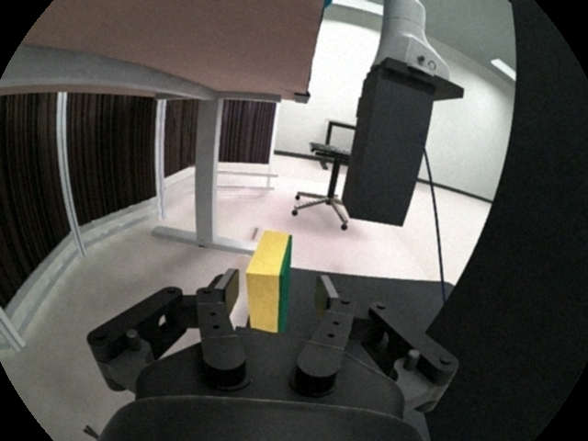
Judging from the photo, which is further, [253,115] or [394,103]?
[253,115]

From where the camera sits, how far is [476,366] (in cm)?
8.9

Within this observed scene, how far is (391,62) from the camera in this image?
0.348 m

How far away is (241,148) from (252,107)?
1.009 ft

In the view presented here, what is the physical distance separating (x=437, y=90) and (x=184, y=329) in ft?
1.968

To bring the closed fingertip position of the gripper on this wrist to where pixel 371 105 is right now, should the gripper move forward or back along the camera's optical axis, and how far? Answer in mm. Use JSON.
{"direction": "forward", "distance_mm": 268}

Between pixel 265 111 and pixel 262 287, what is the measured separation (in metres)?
1.537

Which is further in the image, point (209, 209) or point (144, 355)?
point (209, 209)

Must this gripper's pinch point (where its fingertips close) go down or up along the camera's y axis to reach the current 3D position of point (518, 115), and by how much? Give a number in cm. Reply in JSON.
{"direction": "up", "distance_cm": 11.3}

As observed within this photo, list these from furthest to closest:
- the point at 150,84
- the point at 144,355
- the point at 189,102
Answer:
1. the point at 189,102
2. the point at 150,84
3. the point at 144,355

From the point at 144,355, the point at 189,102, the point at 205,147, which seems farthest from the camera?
the point at 189,102

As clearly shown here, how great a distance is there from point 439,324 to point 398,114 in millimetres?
420

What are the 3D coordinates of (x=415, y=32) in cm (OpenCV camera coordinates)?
(27.7, -42.8, 33.0)

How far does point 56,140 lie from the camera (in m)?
0.434

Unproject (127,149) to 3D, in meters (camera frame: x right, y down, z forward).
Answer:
(-0.739, -0.315, 0.770)

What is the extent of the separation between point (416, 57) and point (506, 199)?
0.448m

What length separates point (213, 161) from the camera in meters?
0.784

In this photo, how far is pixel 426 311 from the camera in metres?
0.527

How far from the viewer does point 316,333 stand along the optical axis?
2.84 inches

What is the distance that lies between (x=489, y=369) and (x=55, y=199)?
106.4cm

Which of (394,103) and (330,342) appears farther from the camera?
(394,103)

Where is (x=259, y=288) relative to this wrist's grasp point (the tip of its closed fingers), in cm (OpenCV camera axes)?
(-1.5, 0.7, 1.8)

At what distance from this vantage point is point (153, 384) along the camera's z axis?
4.2 cm

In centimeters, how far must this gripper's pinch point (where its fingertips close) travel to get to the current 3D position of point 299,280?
47.7

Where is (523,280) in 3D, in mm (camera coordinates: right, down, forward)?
(128, 33, 75)

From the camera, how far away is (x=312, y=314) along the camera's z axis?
496 millimetres

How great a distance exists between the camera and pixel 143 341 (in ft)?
0.216
